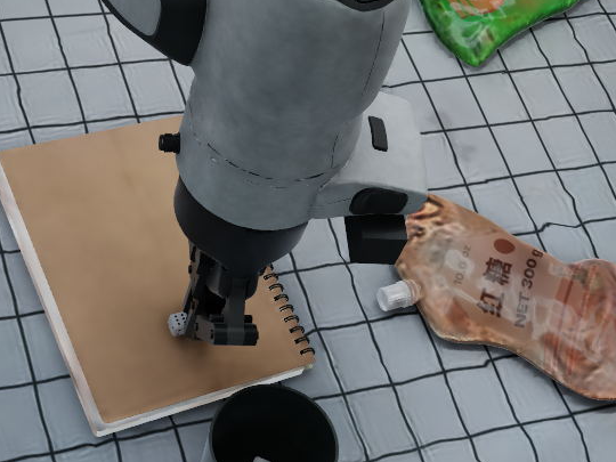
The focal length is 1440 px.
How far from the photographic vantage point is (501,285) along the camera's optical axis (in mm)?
972

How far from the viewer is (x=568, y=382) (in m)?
0.952

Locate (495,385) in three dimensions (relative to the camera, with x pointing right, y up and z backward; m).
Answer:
(0.124, -0.102, -0.952)

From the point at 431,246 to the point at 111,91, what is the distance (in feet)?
0.818

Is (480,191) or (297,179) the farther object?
(480,191)

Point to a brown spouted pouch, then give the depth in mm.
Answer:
(503, 305), 965 mm

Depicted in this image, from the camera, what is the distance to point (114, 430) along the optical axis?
86.7 cm

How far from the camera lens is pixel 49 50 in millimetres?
1020

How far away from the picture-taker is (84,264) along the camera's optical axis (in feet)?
3.016

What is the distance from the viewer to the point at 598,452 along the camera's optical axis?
942 millimetres

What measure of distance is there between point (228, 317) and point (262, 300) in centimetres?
14.0

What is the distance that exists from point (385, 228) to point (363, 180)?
4.0 centimetres

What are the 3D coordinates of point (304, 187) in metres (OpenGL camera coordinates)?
(-0.002, 0.021, -0.712)

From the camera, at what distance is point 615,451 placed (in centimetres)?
94.5

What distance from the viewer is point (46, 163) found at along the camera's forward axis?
955 millimetres

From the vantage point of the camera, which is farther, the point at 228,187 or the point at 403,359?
the point at 403,359

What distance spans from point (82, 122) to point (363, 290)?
0.225 m

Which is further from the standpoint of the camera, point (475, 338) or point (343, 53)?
point (475, 338)
